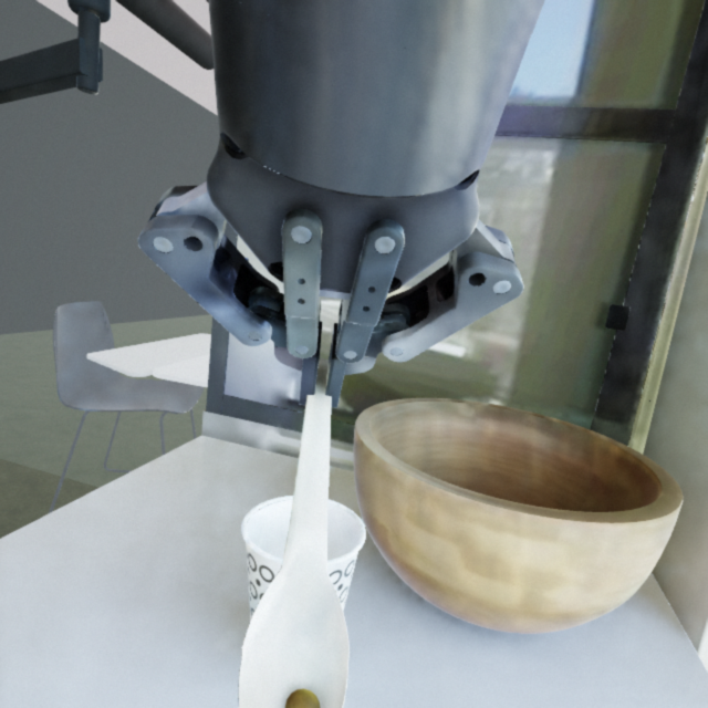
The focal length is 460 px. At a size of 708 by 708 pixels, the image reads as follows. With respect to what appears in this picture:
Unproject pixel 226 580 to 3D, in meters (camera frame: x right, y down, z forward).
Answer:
(-0.121, 0.214, 0.433)

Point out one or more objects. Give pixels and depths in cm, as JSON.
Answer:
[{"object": "spoon", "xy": [304, 646], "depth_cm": 15.4}, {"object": "large brown wooden bowl", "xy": [514, 532], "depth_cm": 32.5}, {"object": "chair", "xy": [84, 393], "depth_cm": 177.4}]

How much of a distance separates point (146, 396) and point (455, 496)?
181.6 cm

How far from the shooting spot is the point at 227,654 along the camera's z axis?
1.157ft

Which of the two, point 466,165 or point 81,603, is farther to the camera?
point 81,603

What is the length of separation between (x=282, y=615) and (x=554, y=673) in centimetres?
33.2

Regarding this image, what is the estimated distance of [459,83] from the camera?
0.299ft

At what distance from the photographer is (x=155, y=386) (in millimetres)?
2016

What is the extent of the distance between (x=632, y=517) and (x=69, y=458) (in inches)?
73.41

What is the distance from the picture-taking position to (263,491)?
0.608 metres

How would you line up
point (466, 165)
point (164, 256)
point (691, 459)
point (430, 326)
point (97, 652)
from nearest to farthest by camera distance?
point (466, 165)
point (164, 256)
point (430, 326)
point (97, 652)
point (691, 459)

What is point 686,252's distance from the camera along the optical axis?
1.912ft

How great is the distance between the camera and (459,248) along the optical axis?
0.506 feet

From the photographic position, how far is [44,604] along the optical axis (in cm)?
37.9

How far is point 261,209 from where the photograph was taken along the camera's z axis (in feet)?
0.450

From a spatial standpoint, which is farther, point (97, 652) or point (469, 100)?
point (97, 652)

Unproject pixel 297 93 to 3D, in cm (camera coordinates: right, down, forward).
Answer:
(-1.1, -5.2, 9.1)

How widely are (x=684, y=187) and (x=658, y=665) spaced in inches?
20.83
